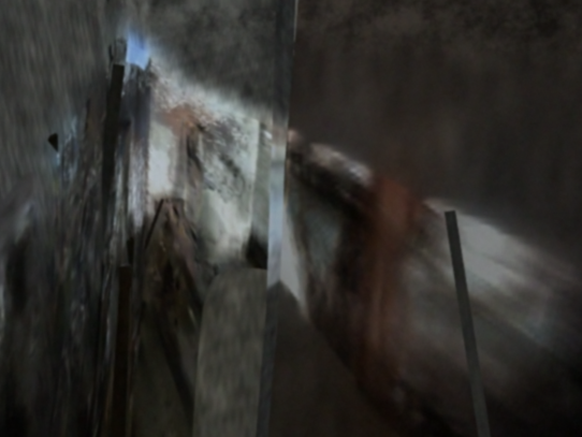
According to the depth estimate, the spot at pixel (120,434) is 220 centimetres from the camera.
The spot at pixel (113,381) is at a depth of 216 centimetres.
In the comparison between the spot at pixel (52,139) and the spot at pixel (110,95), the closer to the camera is the spot at pixel (52,139).
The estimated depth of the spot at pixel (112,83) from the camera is 197 centimetres.
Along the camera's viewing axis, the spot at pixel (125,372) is 218 centimetres out.
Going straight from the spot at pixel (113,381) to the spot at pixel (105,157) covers 57 centimetres.
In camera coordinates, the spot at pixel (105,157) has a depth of 199 centimetres.
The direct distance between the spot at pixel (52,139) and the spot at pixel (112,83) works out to 31 centimetres.
